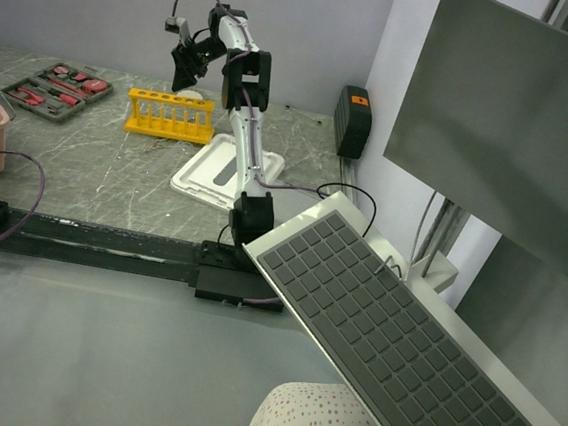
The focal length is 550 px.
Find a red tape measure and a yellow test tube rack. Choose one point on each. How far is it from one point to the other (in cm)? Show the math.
Red tape measure: pixel (89, 86), depth ≈ 156.8 cm
Yellow test tube rack: pixel (182, 129), depth ≈ 150.3 cm
Offset across the image ≈ 31.1 cm
Depth offset = 156.8 − 150.3 = 6.5 cm
Straight-line distance = √(offset across the image² + depth offset²) = √(31.1² + 6.5²) = 31.8 cm
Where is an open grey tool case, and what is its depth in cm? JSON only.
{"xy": [59, 103], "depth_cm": 148.6}
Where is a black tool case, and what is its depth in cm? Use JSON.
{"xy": [353, 125], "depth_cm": 153.1}
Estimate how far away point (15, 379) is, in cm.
89.8
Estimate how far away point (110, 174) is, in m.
1.334
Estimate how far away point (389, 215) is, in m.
1.255
